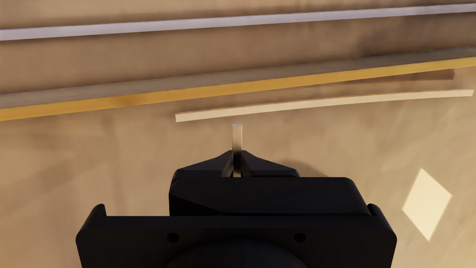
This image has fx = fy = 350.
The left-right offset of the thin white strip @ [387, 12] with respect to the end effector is 11.2 centimetres right.
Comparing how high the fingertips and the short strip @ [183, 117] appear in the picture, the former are lower.
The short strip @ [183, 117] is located 5.6 centimetres from the end effector's fingertips.
